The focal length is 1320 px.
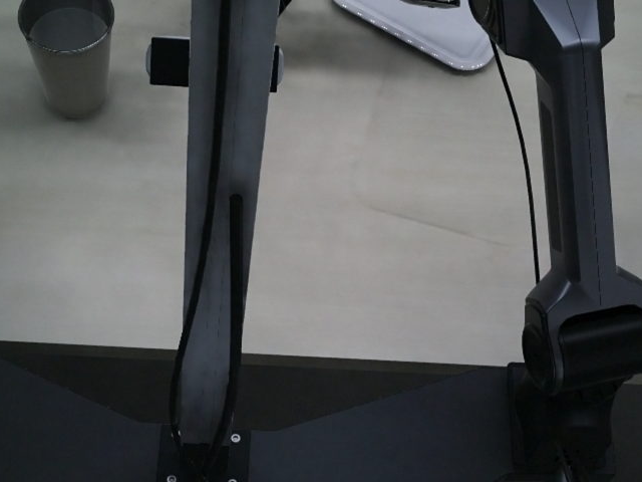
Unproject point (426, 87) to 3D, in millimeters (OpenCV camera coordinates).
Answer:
(110, -158, 1370)

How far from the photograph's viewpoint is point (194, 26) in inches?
24.07

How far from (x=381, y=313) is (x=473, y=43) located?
338 mm

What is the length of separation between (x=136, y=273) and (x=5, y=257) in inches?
4.84

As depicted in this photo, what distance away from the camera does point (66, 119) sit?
1.32m

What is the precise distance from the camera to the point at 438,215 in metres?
1.29

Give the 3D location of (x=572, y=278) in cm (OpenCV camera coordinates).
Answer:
(19.1, 2.9, 100.6)

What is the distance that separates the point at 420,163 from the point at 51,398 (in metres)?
0.44

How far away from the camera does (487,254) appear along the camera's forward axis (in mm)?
1277

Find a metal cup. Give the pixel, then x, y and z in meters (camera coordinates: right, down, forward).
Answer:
[61, 58], at (-0.237, -0.167, 1.215)

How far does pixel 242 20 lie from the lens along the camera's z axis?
60.8cm

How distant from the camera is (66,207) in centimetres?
126.7

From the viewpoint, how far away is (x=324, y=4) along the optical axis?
4.637ft

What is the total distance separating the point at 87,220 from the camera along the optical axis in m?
1.26

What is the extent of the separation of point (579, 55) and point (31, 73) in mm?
613

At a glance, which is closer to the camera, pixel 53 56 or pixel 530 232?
pixel 53 56

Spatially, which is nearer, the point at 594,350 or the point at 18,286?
the point at 594,350

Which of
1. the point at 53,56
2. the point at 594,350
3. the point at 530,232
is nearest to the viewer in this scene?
the point at 594,350
